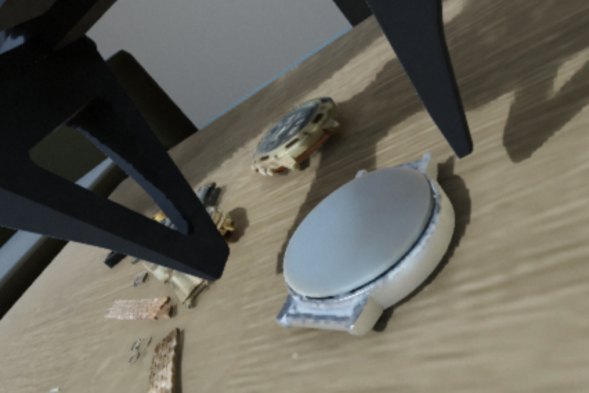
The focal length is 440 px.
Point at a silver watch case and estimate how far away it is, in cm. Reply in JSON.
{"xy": [351, 314], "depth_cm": 9.6}
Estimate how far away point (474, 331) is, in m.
0.083
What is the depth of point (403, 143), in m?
0.154
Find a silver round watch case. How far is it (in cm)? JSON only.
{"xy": [335, 252], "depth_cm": 11.1}
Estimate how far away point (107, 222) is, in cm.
10.7
